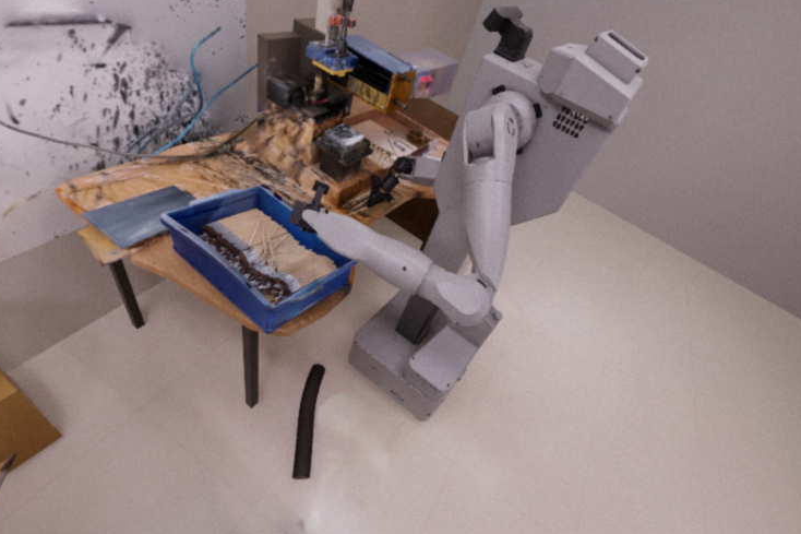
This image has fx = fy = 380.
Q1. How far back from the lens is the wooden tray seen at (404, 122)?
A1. approximately 217 cm

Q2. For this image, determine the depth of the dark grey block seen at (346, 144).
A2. approximately 138 cm

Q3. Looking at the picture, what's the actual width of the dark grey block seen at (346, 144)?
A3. approximately 19 cm

